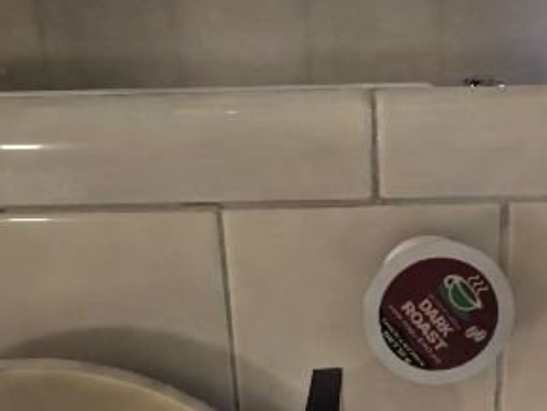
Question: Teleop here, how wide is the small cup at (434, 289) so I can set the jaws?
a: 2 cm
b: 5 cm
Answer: b

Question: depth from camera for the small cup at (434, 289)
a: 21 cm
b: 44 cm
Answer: a

